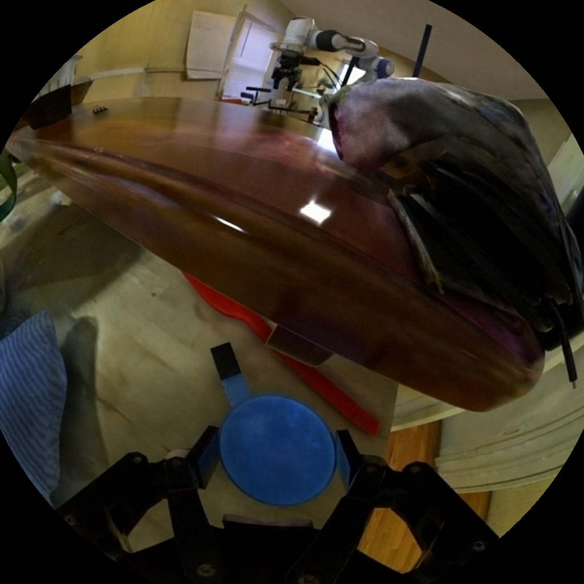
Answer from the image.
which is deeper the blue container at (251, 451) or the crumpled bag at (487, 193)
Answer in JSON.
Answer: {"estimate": "blue container"}
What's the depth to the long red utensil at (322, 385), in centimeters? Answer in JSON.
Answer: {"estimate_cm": 18.4}
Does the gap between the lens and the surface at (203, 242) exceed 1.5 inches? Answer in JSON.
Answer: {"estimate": true}
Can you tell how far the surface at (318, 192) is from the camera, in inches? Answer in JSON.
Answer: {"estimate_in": 3.4}
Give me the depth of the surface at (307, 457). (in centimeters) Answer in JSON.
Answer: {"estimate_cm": 12.4}
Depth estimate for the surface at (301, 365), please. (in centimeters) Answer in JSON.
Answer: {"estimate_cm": 19.1}
